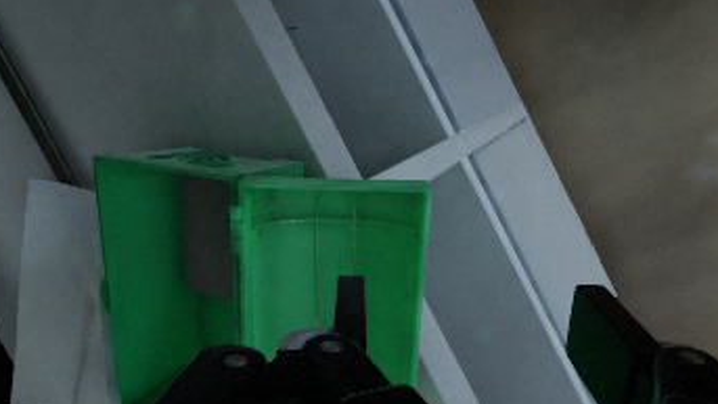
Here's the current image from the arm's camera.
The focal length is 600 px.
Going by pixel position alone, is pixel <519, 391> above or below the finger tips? In the picture, pixel <519, 391> is below the finger tips.
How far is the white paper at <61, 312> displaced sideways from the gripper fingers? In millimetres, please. 214 mm left, roughly.
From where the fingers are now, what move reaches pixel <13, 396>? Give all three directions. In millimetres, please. 245 mm left, 146 mm down and 162 mm forward, gripper frame.
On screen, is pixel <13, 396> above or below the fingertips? Pixel <13, 396> appears below the fingertips in the camera image.
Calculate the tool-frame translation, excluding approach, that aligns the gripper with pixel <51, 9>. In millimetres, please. To line the gripper up with pixel <51, 9> in its own frame, it should move 205 mm left and 81 mm up.
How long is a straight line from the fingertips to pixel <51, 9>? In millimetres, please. approx 303 mm
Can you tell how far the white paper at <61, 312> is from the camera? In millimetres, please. The camera is 377 mm from the white paper at <61, 312>.
